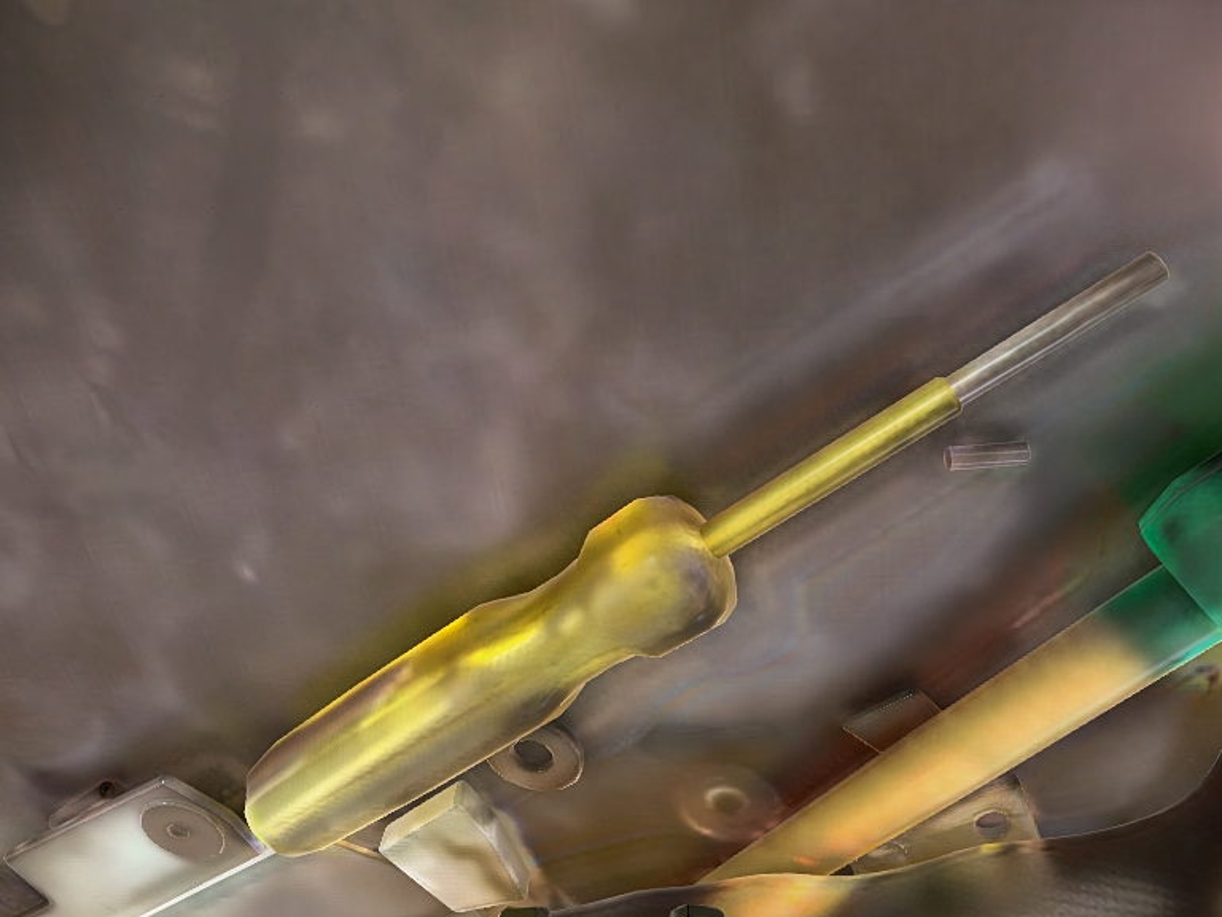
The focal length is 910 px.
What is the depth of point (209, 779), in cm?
13.5
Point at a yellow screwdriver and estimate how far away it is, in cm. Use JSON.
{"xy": [651, 554], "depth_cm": 9.4}
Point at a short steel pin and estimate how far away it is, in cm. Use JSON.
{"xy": [1015, 457], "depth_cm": 10.0}
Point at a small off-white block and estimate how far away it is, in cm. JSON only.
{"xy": [459, 847], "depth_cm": 13.0}
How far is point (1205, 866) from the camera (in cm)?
10.4
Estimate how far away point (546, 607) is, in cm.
10.2
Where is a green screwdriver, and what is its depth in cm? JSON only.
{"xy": [1189, 550], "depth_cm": 9.0}
